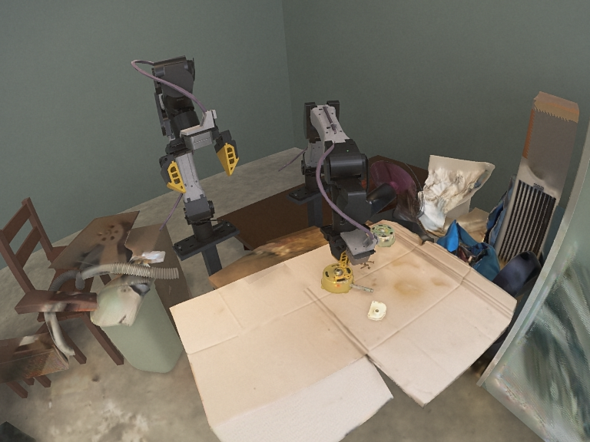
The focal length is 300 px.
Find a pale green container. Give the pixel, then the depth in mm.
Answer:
[131, 328], 877 mm

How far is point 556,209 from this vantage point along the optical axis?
0.830m

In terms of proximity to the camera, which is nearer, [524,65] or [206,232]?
[206,232]

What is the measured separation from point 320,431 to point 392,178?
3.725 ft

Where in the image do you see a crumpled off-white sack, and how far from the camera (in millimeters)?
[459, 181], 1211 millimeters

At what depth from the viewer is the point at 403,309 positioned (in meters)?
0.648

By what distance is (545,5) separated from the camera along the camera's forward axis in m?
0.940

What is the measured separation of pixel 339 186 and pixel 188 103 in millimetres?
339

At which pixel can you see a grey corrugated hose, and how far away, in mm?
(170,275), 943 mm

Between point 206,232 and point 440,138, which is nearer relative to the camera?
point 206,232

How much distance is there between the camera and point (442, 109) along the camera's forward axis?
179.0cm

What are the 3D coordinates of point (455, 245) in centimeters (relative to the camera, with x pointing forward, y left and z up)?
(117.9, -68.9, -10.4)

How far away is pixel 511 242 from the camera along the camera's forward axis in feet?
3.506

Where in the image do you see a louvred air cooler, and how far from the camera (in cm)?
(555, 114), 73.4 cm

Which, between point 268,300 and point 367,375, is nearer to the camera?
point 367,375

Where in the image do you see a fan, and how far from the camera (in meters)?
[394,181], 1.362 meters

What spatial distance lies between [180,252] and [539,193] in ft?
4.203

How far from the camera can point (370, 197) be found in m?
1.354

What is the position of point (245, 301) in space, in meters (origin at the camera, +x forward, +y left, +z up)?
(0.715, 0.120, -0.197)

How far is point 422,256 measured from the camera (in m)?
0.799

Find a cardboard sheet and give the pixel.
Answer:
(296, 387)

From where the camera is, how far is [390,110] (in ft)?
6.993

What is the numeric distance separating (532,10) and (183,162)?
6.247ft
